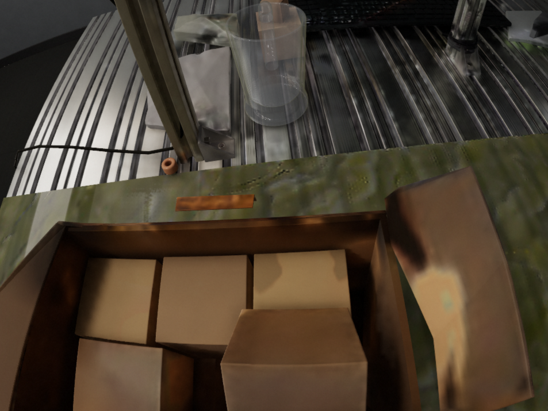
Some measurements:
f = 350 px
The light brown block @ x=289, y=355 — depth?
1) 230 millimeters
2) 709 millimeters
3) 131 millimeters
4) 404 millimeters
3) 131 millimeters
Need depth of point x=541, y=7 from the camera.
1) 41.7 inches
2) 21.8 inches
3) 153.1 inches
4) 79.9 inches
2) 21.8 inches
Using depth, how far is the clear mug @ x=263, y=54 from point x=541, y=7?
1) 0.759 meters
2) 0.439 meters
1) 0.759 meters
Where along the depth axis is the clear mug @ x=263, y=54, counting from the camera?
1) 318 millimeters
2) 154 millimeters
1) 318 millimeters
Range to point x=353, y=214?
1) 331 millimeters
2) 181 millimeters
2) 181 millimeters
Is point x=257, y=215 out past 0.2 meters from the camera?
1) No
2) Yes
2) Yes
